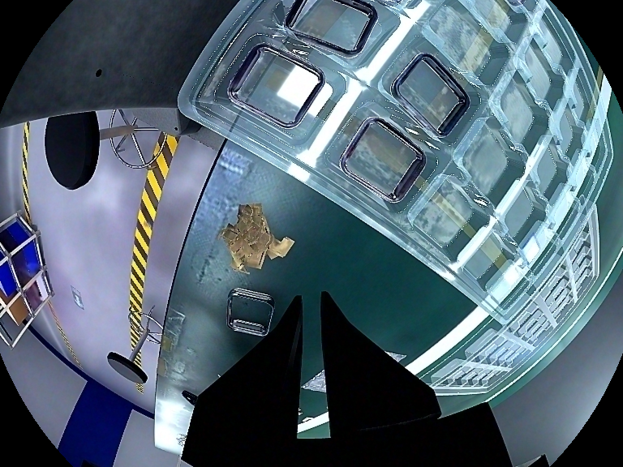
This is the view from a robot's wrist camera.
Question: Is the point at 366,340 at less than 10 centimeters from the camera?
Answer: Yes.

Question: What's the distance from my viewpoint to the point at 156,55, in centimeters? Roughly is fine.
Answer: 9 centimeters.

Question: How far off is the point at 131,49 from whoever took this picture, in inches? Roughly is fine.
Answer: 3 inches.

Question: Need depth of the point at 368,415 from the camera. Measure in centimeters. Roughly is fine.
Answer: 3 centimeters.

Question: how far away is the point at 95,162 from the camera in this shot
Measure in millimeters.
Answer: 421 millimeters.

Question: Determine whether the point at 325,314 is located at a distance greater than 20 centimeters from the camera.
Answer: No.

